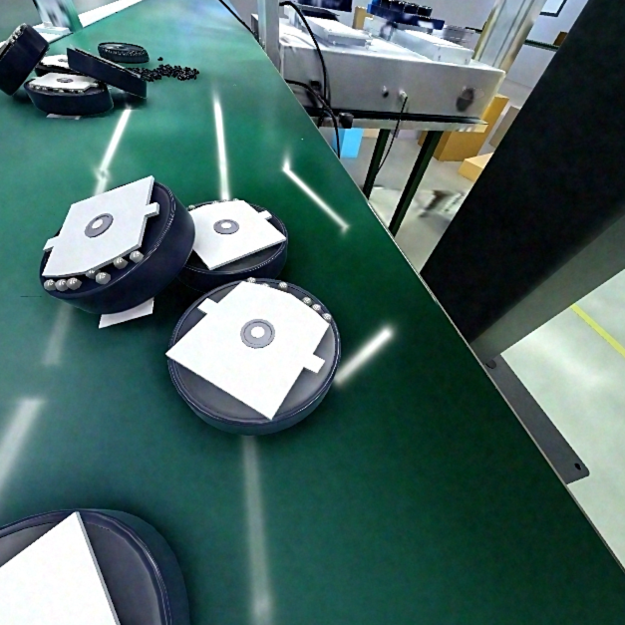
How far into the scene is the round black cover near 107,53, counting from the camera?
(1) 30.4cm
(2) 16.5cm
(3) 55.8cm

1

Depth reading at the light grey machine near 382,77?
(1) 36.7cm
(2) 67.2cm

2

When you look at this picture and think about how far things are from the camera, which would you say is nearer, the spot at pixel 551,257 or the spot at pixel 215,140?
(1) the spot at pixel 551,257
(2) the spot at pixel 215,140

2

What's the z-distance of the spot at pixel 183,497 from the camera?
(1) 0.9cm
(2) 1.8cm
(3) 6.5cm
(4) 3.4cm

3

